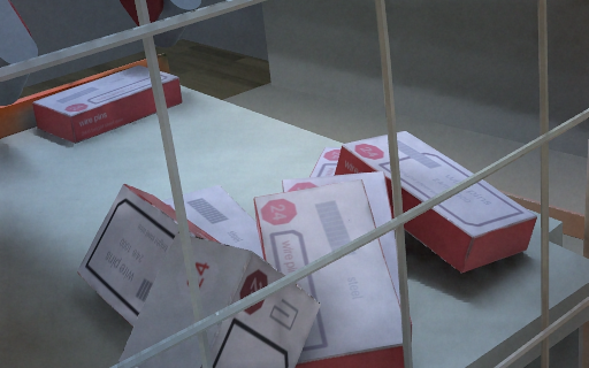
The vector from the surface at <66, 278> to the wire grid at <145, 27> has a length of 20 cm.
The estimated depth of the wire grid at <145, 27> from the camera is 19 cm.
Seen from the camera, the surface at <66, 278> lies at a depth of 37 cm.
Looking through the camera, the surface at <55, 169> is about 46 cm away.
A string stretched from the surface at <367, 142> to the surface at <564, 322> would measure 10 cm.
